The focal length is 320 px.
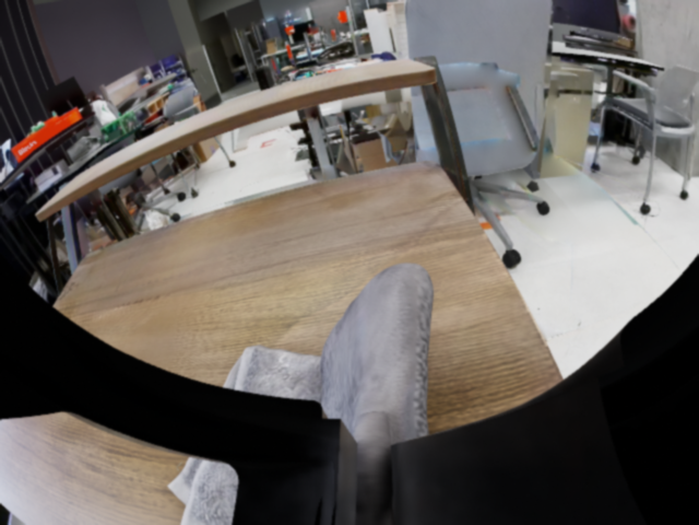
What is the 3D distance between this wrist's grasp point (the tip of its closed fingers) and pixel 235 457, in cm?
5.7

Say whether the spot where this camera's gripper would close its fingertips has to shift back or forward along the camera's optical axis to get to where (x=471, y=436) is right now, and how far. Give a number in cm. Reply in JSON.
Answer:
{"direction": "back", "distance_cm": 4.4}

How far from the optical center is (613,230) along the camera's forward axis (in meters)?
1.122

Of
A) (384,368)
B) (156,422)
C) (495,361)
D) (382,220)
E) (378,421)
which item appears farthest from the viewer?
(382,220)

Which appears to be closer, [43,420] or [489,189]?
[43,420]

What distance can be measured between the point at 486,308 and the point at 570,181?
176.1cm

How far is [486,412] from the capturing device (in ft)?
0.529

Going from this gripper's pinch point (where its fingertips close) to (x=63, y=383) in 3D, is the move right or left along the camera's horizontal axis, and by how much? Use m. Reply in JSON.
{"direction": "left", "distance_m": 0.022}

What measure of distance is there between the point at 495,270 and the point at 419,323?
0.535 ft

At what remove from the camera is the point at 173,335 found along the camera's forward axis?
0.853ft

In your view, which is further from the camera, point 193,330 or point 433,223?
point 433,223

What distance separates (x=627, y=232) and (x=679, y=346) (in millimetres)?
1685

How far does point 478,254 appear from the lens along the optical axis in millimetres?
256

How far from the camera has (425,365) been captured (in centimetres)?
9.8

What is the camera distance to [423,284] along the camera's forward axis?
0.395 ft

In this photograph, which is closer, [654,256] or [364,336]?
[364,336]

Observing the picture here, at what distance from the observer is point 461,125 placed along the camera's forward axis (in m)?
0.899

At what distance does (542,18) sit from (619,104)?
40.11 inches

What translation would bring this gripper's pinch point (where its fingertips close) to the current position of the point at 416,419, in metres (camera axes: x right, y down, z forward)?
(0.014, -0.006, 0.011)

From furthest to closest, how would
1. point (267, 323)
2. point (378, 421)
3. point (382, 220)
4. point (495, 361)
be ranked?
point (382, 220) > point (267, 323) > point (495, 361) > point (378, 421)

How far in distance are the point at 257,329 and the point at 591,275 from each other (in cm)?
127.1

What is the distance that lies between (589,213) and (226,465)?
1.694m

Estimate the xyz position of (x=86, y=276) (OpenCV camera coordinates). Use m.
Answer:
(-0.426, 0.022, 0.390)

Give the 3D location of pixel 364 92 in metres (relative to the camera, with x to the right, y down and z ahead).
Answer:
(0.015, -0.171, 0.288)

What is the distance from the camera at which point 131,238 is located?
43.5 centimetres

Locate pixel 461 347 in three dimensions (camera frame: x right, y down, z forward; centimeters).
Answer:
(7.5, 5.7, 19.8)

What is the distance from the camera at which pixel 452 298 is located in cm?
23.0
